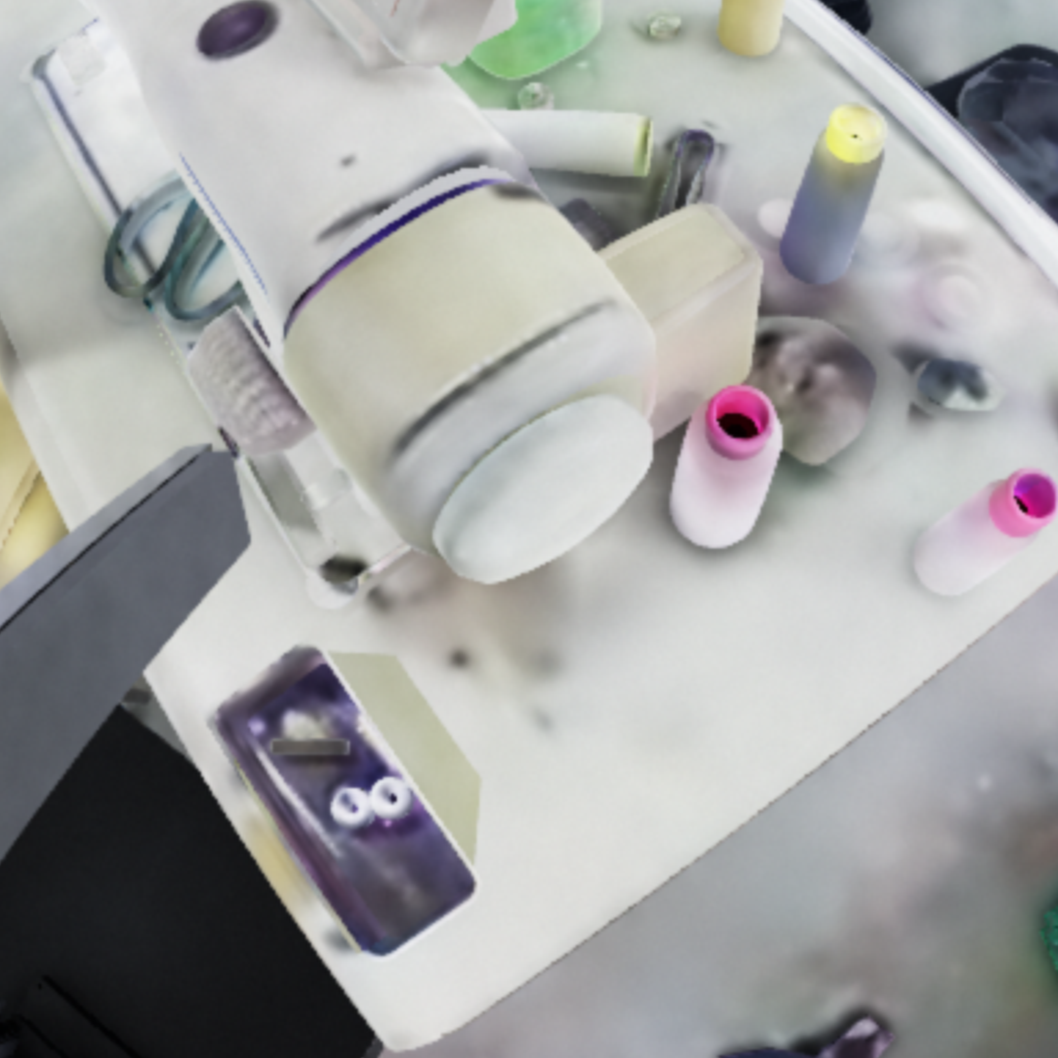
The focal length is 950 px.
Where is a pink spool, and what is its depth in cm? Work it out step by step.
Pixel: (725, 502)
Endpoints: (680, 451), (770, 481)
Apparent span = √((770 − 680)² + (481 − 451)²) = 95 px
Actual span ≈ 3.8 cm
Distance = focal length × actual span / apparent span = 950 × 3.8 / 95 = 38.0 cm
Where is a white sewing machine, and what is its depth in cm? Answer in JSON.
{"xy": [431, 230], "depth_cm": 24.2}
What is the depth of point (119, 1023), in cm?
82.1
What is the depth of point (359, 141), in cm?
23.3
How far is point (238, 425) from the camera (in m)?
0.301
